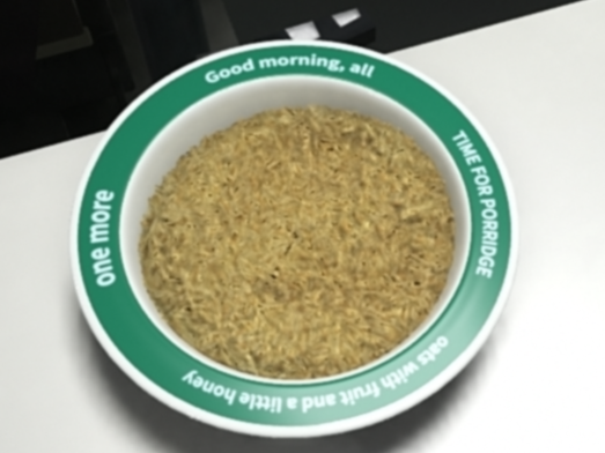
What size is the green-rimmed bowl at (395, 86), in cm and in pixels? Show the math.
Actual size ≈ 16.6 cm
Edges: (68, 239), (520, 239)
Size in the image = 520 - 68 = 452 px
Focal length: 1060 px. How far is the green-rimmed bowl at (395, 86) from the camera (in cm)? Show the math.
Distance = focal length * actual size / size in the image = 1060 * 16.6 / 452 = 38.9 cm
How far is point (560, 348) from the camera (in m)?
0.43
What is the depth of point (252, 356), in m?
0.38
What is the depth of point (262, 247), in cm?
40.2
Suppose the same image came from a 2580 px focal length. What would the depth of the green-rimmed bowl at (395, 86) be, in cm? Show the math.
Distance = focal length * actual size / size in the image = 2580 * 16.6 / 452 = 94.8 cm
